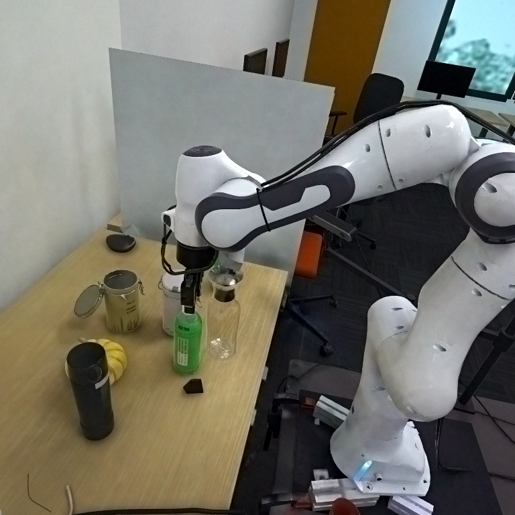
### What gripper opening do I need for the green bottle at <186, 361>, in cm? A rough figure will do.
6

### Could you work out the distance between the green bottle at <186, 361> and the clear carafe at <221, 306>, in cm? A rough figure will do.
16

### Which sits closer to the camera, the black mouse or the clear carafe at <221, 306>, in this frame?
clear carafe

